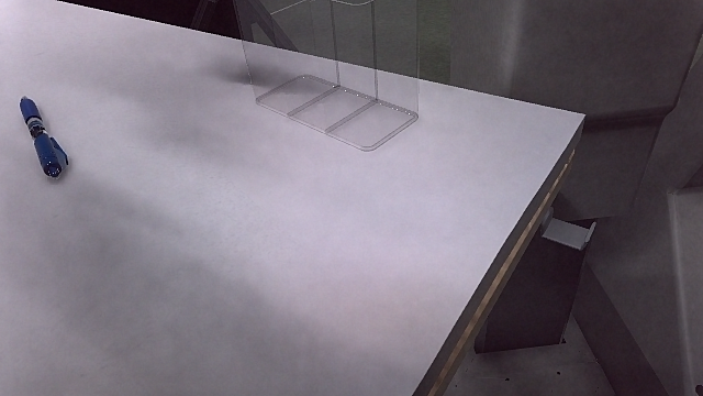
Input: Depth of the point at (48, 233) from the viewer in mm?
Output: 312
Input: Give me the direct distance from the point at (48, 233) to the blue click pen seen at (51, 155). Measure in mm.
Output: 77
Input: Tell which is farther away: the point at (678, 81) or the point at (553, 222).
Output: point at (678, 81)
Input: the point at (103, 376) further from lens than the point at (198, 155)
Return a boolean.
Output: false
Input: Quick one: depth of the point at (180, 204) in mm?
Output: 325
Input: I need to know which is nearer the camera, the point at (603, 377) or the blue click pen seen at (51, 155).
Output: blue click pen seen at (51, 155)
